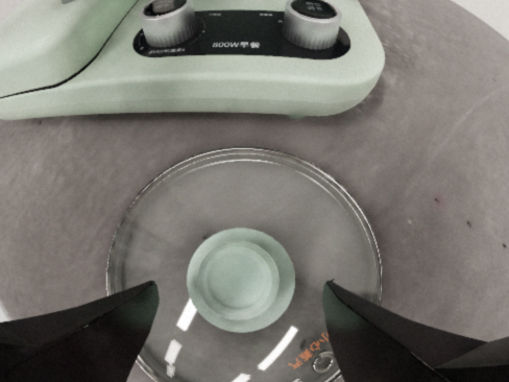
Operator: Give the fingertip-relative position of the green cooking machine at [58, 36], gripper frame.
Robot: left by 105 mm, up by 121 mm and forward by 24 mm
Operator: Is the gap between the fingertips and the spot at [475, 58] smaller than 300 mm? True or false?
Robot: false
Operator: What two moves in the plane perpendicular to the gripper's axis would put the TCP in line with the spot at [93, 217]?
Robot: left by 101 mm and up by 10 mm
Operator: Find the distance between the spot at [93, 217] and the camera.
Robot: 140 mm
